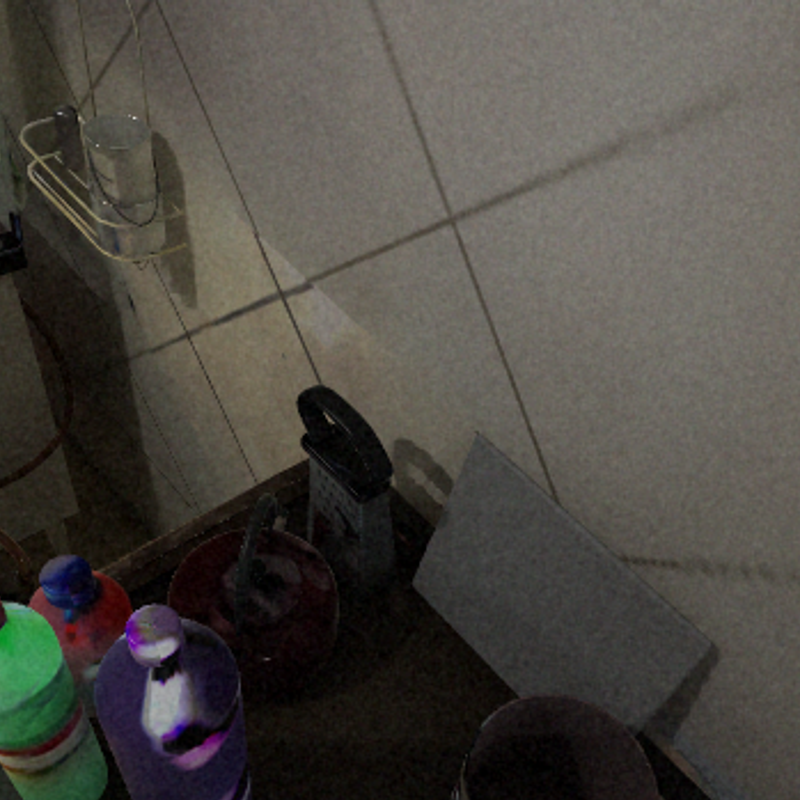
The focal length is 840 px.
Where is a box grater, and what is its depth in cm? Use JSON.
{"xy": [342, 528], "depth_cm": 91.9}
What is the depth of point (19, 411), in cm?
147.5
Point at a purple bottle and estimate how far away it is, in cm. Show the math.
Location: (152, 734)
Endpoints: (105, 738), (245, 723)
Apparent size = sqrt((245 - 105)**2 + (738 - 723)**2) = 141 px
Physical size ~ 10.1 cm
Distance from the camera = focal length * physical size / apparent size = 840 * 10.1 / 141 = 60.2 cm
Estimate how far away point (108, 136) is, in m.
1.047
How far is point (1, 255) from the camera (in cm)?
124.6
